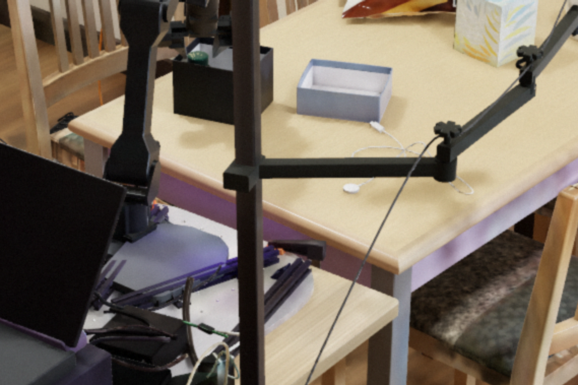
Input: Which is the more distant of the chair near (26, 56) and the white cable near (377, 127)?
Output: The chair is more distant.
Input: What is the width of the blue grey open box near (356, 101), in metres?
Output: Roughly 0.18 m.
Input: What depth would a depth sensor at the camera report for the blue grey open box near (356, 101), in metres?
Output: Somewhere near 3.70 m.
